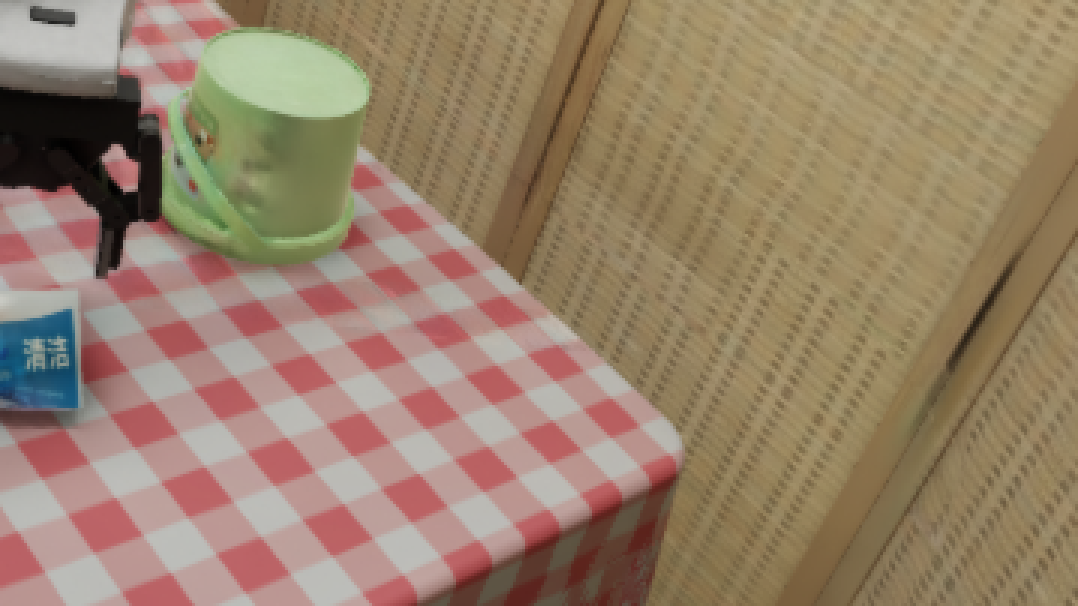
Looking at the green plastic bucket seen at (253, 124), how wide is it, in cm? 13.5 cm
